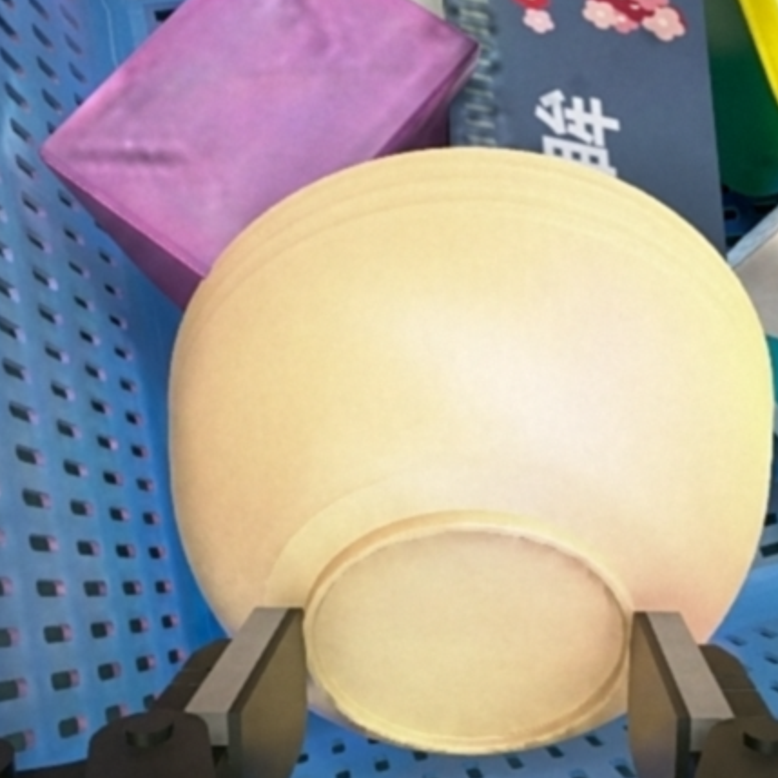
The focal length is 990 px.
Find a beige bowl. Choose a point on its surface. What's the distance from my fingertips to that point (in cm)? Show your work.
Where the fingertips would meet: at (467, 681), depth: about 14.6 cm
Beige bowl: at (408, 341), depth: about 13.9 cm
Ahead = object depth - fingertip depth = 13.9 - 14.6 = -0.7 cm
Right of the fingertips: about -0.8 cm
Down from the fingertips: about -5.0 cm
Straight-line distance = sqrt(ahead^2 + right^2 + down^2) = sqrt((-0.7)^2 + (-0.8)^2 + (-5.0)^2) = 5.1 cm
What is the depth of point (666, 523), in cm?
14.5
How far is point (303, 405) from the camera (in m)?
0.141
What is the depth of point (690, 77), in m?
0.205
